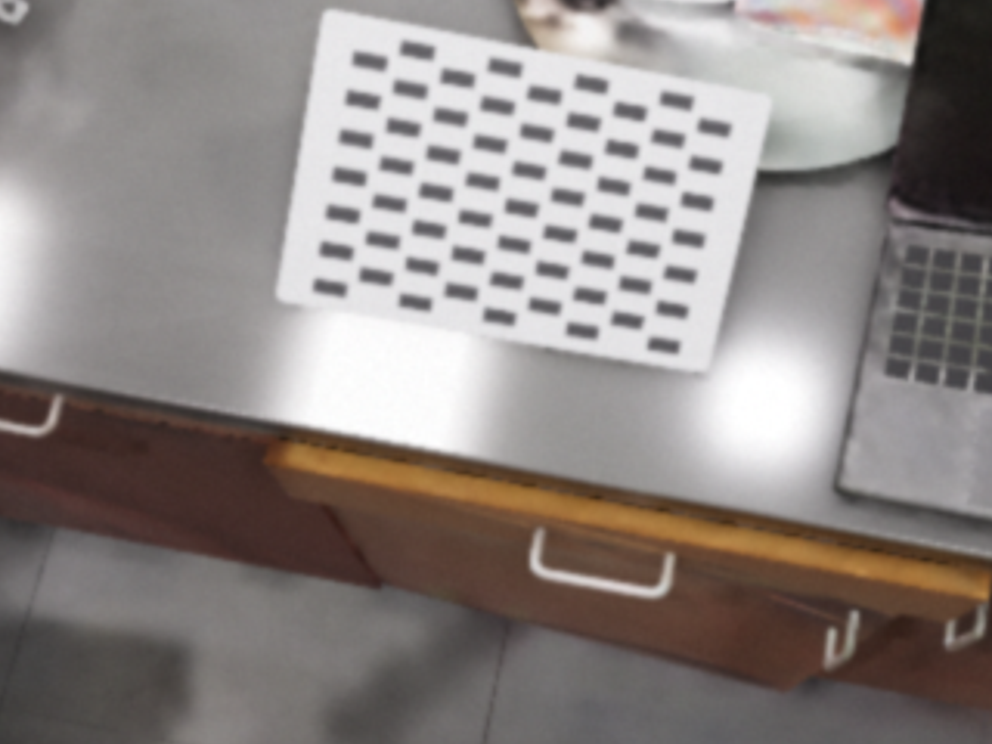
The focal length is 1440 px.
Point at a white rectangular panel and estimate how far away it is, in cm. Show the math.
Pixel: (565, 162)
Edges: (301, 155), (740, 230)
Span in the image = √((740 - 301)² + (230 - 155)²) = 445 px
Real span ≈ 30.7 cm
Distance = focal length · real span / span in the image = 1440 · 30.7 / 445 = 99.3 cm
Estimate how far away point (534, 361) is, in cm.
98.7
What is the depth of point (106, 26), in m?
1.073
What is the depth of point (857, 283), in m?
1.003
